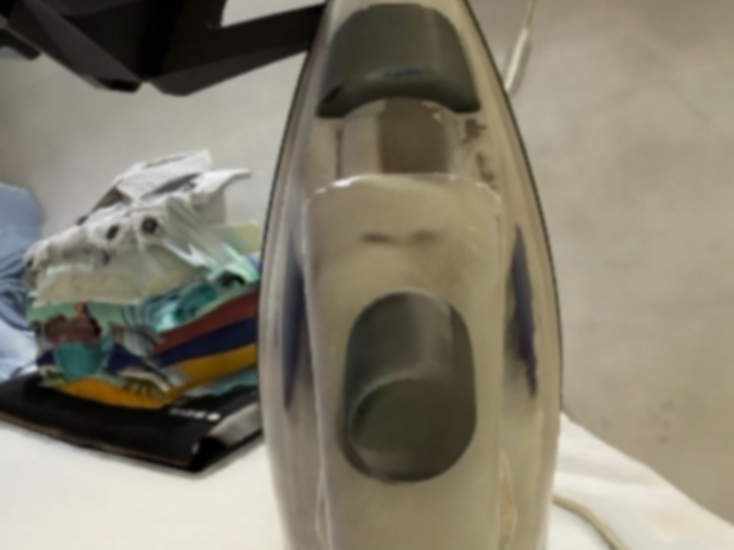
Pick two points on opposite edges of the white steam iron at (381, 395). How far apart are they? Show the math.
Actual size ≈ 7.8 cm
Edge pixels: (259, 395), (561, 395)
Apparent size = 561 - 259 = 302 px
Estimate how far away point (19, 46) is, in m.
0.16
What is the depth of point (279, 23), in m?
0.15
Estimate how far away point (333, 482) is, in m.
0.08
